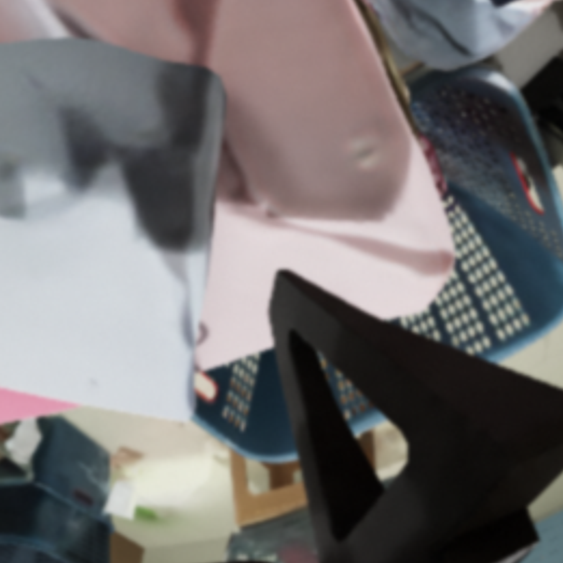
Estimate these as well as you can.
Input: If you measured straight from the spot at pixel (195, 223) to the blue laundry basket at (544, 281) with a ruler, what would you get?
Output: Approximately 0.672m
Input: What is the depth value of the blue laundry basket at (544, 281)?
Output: Approximately 0.663m
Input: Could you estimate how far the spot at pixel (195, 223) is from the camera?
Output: Approximately 0.123m
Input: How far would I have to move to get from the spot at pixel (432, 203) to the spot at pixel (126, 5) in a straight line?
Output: Approximately 0.104m
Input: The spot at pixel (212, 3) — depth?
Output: Approximately 0.095m
